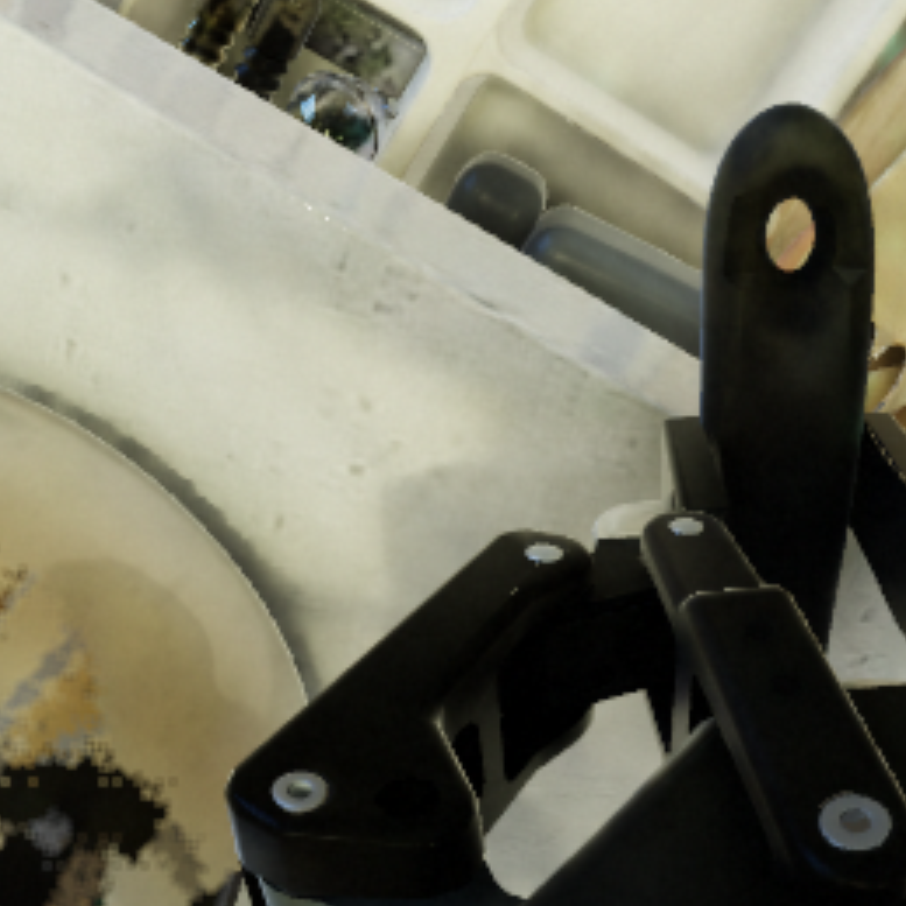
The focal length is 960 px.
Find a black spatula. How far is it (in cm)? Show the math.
Pixel: (753, 327)
Edge pixels: (699, 377), (866, 377)
Size in pixels = 866 - 699 = 167 px
True size ≈ 2.7 cm
Distance = focal length * true size / size in pixels = 960 * 2.7 / 167 = 15.5 cm
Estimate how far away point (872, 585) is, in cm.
19.3
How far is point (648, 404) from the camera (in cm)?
17.5
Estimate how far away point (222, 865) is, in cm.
13.5
